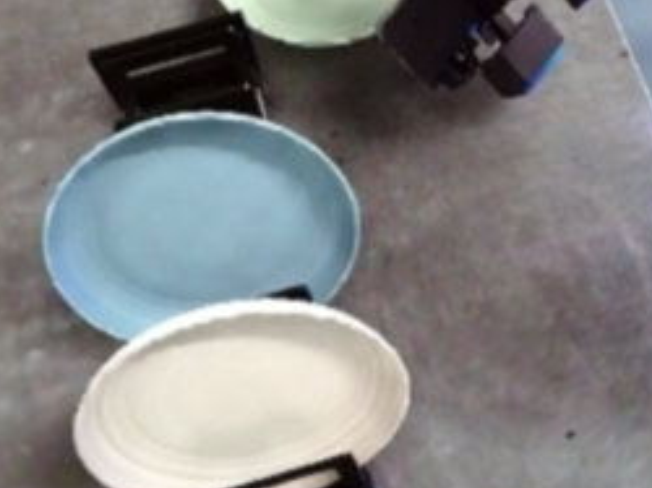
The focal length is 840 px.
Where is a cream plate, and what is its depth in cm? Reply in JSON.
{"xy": [191, 397], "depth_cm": 51.2}
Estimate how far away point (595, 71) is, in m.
0.687
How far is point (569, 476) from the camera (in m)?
0.586
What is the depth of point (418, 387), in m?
0.611
